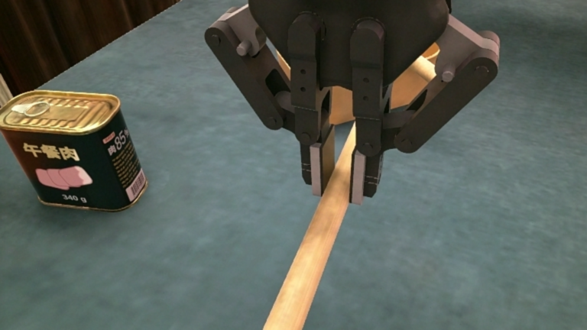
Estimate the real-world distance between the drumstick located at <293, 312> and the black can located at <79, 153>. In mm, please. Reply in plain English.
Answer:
The Euclidean distance from the drumstick located at <293, 312> to the black can located at <79, 153> measures 246 mm.
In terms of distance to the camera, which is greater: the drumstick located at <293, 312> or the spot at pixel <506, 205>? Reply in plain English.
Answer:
Seen from the camera, of the drumstick located at <293, 312> and the spot at pixel <506, 205> the further one is the spot at pixel <506, 205>.
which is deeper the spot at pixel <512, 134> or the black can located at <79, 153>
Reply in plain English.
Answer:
Comparing the spot at pixel <512, 134> with the black can located at <79, 153>, the object at greater depth is the spot at pixel <512, 134>.
